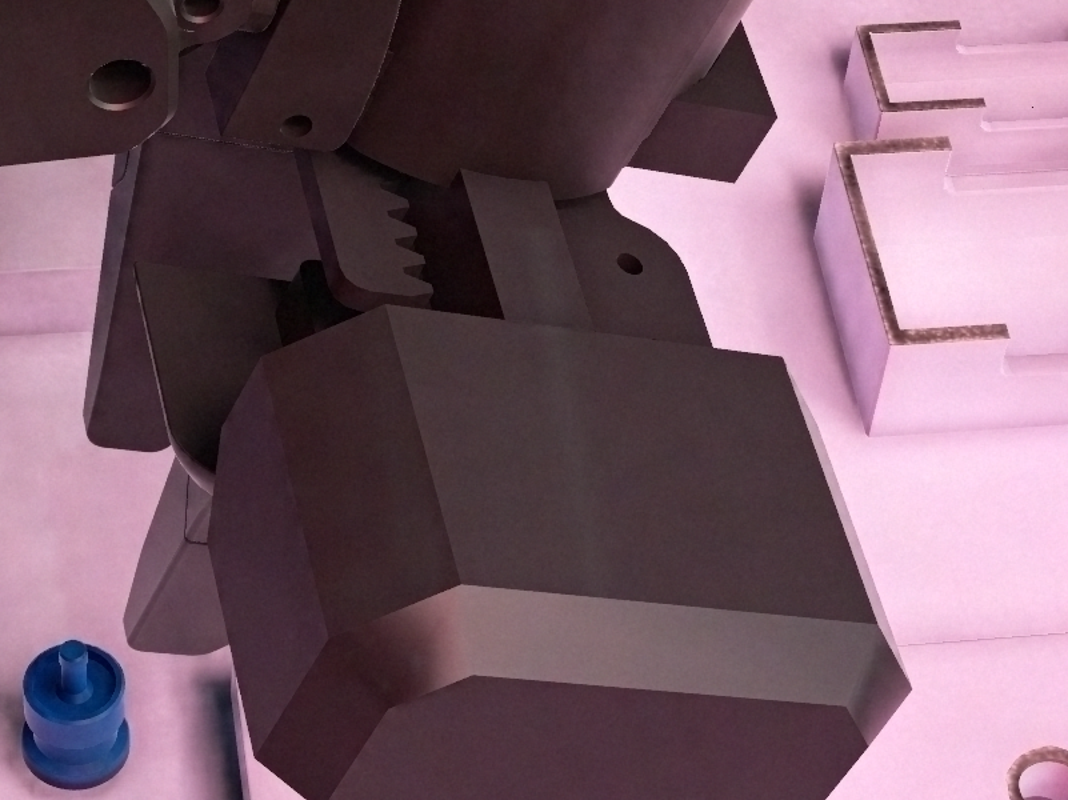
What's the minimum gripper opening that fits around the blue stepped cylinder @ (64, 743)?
1.3 centimetres

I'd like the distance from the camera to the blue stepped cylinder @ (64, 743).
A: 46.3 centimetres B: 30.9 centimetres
A

